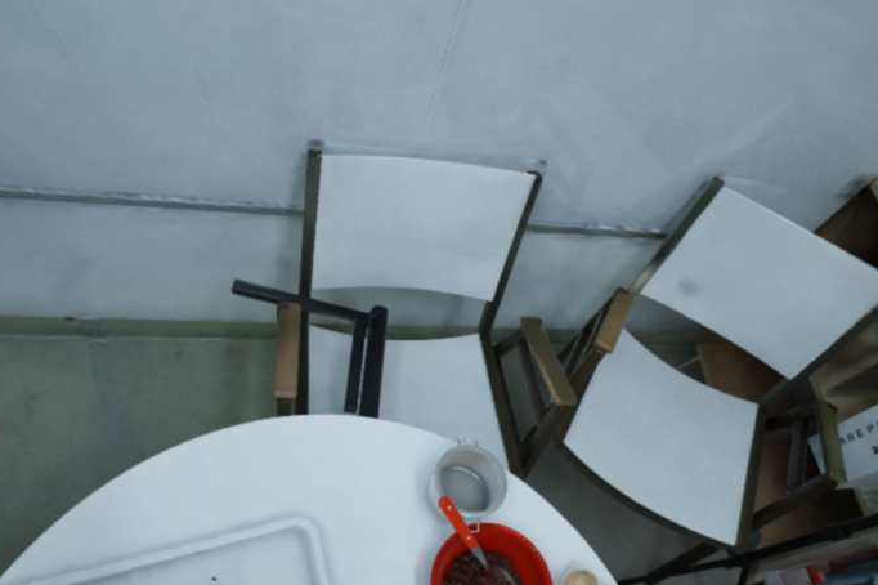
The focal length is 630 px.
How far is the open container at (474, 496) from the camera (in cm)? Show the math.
Real span ≈ 9.8 cm
Edges: (437, 463), (496, 510)
Apparent span = √((496 - 437)² + (510 - 463)²) = 75 px
Depth = focal length · real span / apparent span = 630 · 9.8 / 75 = 82.3 cm
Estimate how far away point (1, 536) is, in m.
1.397
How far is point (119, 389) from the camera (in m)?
1.608
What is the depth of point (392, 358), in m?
1.435
